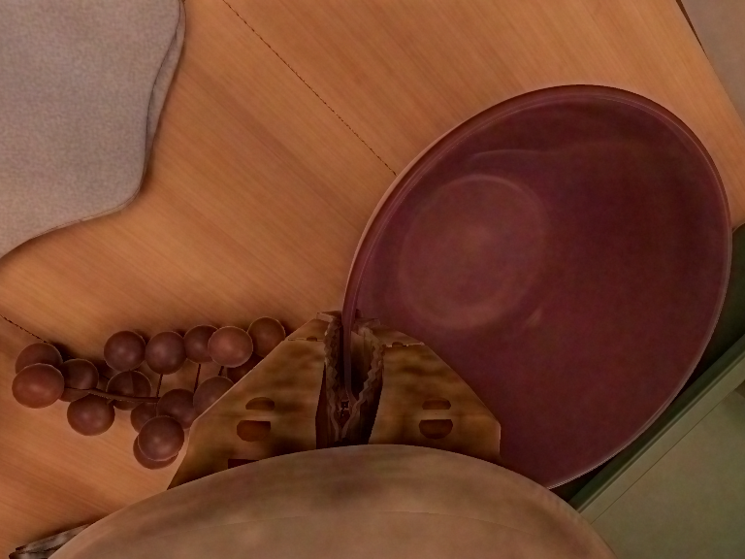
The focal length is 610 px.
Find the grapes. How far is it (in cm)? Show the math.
Pixel: (172, 414)
Edge pixels: (147, 344), (159, 469)
Size in pixels = √((159 − 147)² + (469 − 344)²) = 126 px
Actual size ≈ 5.0 cm
Depth = focal length × actual size / size in pixels = 610 × 5.0 / 126 = 24.2 cm
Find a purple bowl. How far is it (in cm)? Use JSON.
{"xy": [566, 299], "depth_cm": 28.6}
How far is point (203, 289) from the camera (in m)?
0.27
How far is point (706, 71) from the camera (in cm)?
30.1
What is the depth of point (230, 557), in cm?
7.3
